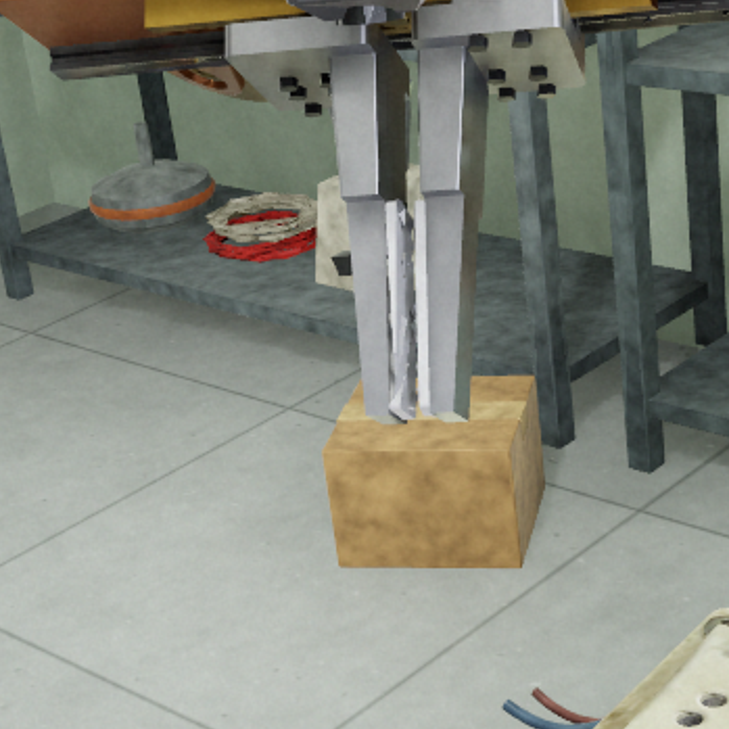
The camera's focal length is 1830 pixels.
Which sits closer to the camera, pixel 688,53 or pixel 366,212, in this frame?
Pixel 366,212.
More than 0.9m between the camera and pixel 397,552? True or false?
True.
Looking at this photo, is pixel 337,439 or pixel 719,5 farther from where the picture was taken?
Looks like pixel 337,439.
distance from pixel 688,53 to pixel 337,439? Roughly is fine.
Roughly 0.6m in a straight line.
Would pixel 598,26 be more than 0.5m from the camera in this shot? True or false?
False.
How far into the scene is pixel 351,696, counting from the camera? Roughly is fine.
Roughly 1.9m from the viewpoint.
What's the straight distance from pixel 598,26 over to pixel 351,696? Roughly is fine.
Somewhere around 1.6m.
